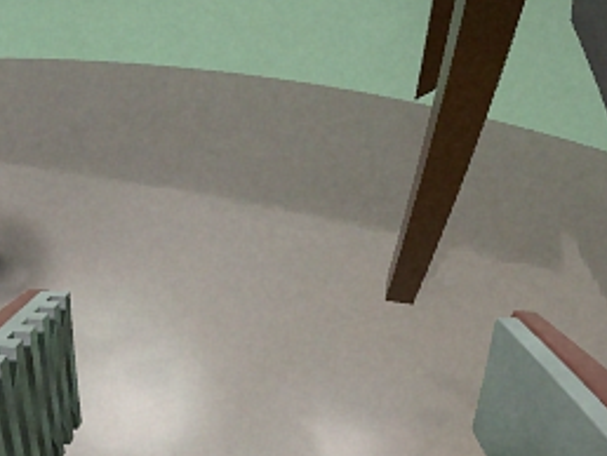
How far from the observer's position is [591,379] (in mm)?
55

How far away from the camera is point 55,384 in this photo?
64mm

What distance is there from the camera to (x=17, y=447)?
5.1cm

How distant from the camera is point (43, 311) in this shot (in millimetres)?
64

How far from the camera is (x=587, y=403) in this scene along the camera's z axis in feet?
0.166

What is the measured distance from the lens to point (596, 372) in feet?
0.185

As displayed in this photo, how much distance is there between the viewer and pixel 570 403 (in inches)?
2.05

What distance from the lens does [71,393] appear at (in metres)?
0.070
